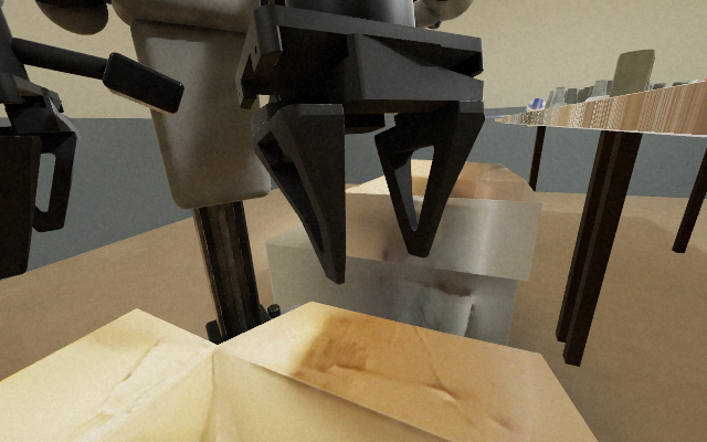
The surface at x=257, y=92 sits 14.2 centimeters from the camera.
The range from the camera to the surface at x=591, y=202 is 87.2 centimeters.
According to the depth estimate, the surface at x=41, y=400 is 28.5 centimeters from the camera.
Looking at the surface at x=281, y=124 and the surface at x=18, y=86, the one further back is the surface at x=18, y=86.
